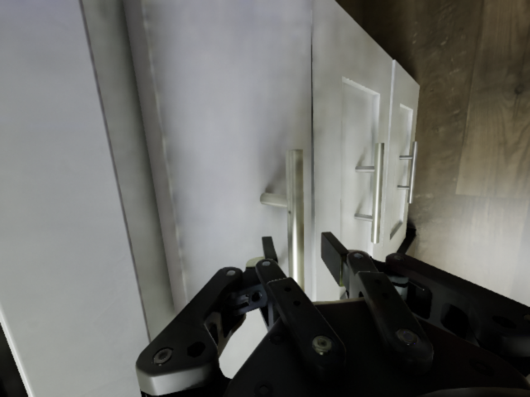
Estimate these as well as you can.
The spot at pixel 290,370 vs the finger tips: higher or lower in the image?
lower
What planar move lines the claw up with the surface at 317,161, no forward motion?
right 4 cm, up 6 cm
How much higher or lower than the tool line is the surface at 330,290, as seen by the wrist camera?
down 11 cm
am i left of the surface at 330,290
yes
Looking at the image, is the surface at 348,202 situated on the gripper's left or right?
right
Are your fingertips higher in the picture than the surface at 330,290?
yes
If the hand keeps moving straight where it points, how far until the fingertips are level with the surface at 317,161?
8 cm
